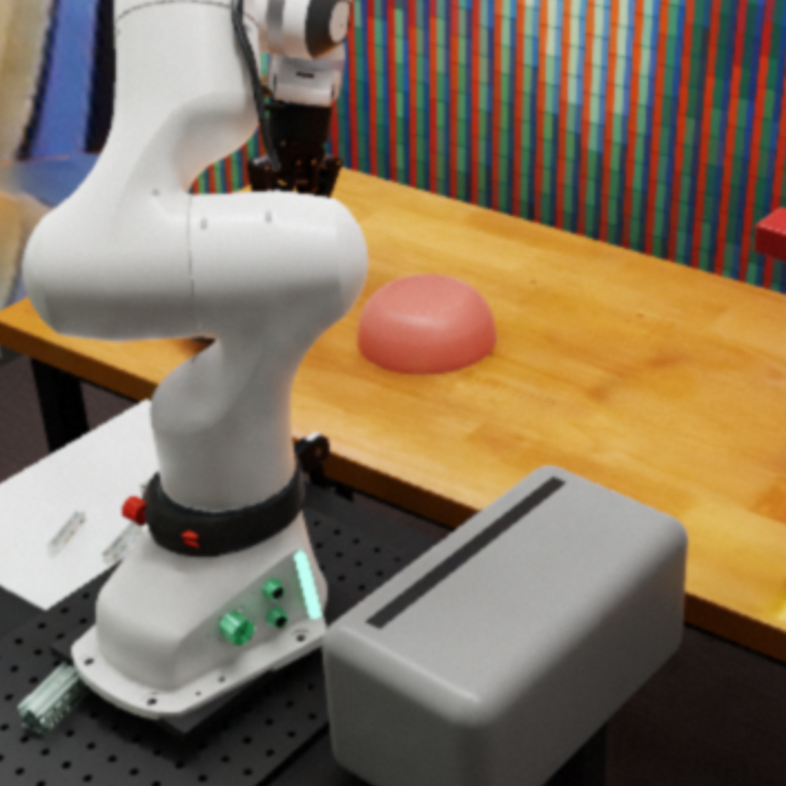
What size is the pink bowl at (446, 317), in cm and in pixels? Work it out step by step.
True size ≈ 15.9 cm
Edge pixels: (359, 323), (493, 323)
Apparent size = 493 − 359 = 134 px
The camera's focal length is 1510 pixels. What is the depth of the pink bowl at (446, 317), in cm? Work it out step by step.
Distance = focal length × true size / apparent size = 1510 × 15.9 / 134 = 179.2 cm
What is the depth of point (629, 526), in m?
1.27
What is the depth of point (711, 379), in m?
1.77
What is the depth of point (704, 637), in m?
2.49
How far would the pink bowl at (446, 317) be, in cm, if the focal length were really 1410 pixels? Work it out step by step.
Distance = focal length × true size / apparent size = 1410 × 15.9 / 134 = 167.3 cm
